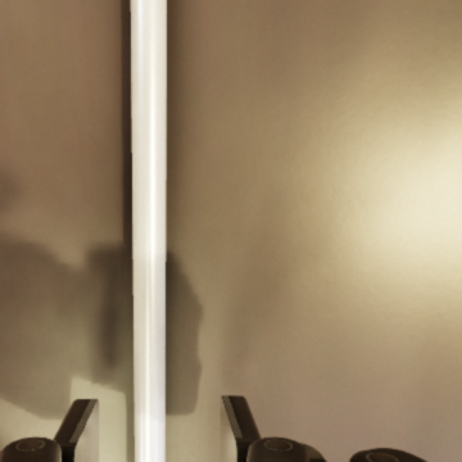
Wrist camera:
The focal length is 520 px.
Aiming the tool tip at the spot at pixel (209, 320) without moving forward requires 0.015 meters to the right and 0.029 meters up.
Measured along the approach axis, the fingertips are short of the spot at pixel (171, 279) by 0.011 meters.
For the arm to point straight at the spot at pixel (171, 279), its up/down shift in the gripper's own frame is 0.042 meters up.
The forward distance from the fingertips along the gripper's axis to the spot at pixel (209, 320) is 0.014 meters.
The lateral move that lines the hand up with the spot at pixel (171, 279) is 0.003 meters to the right.
